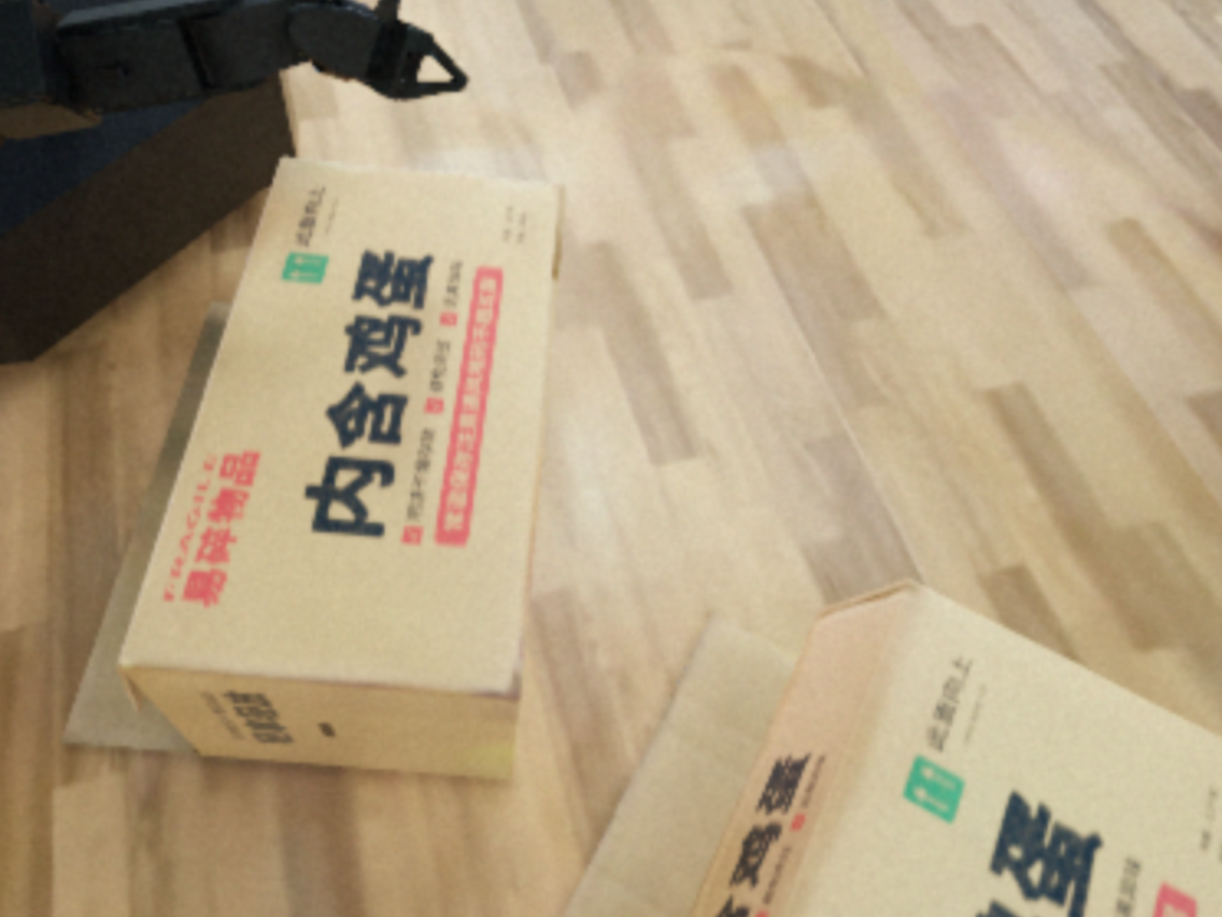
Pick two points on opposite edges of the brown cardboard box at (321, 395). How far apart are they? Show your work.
Real span ≈ 65.6 cm
Endpoints: (288, 762), (342, 165)
Span in pixels = √((342 − 288)² + (762 − 165)²) = 599 px
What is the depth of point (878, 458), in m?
1.376
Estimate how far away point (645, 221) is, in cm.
159.3
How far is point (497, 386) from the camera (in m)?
1.029
